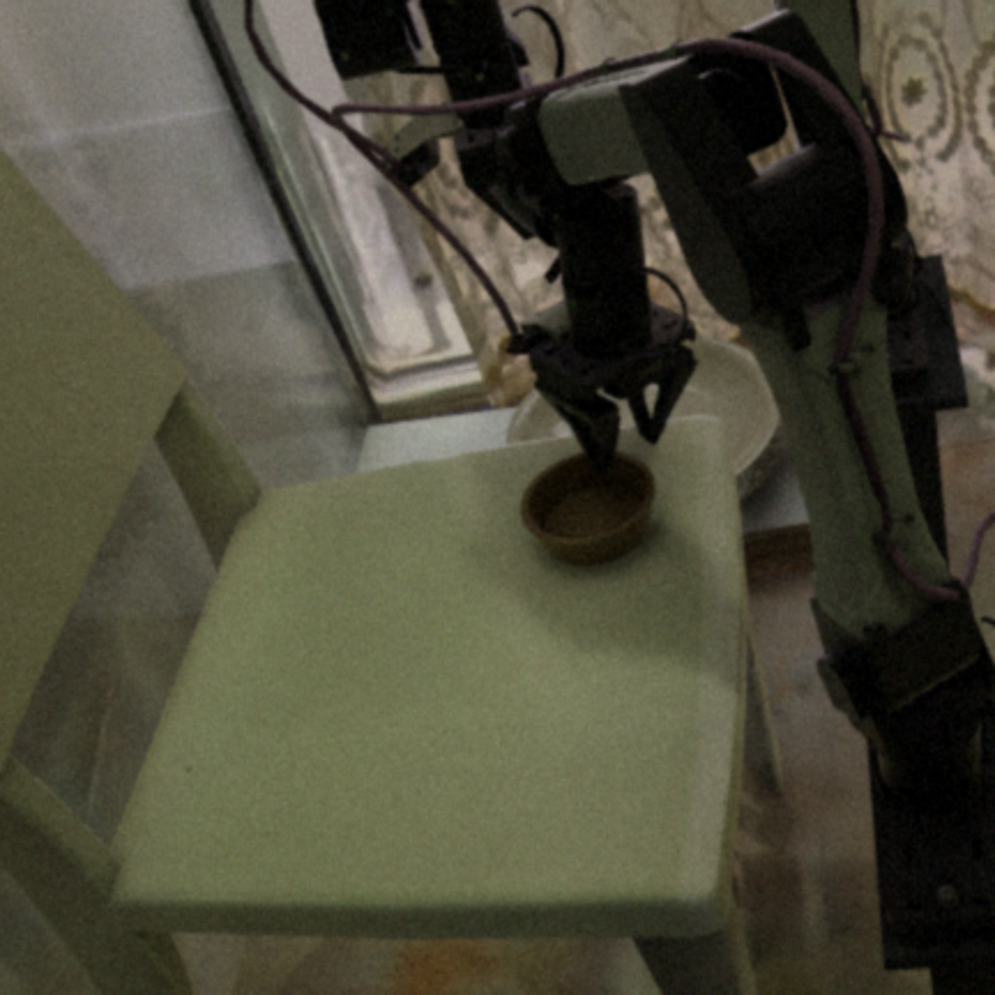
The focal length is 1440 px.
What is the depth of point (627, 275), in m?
0.937
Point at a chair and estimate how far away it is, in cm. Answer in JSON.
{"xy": [438, 632], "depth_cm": 100.9}
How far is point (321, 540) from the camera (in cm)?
110.9
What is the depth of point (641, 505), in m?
1.057
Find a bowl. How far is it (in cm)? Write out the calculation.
Position in the image: (618, 512)
Opposite edges: (521, 509), (654, 509)
Size in the image = 654 − 521 = 133 px
Real size ≈ 9.9 cm
Depth = focal length × real size / size in the image = 1440 × 9.9 / 133 = 107.2 cm
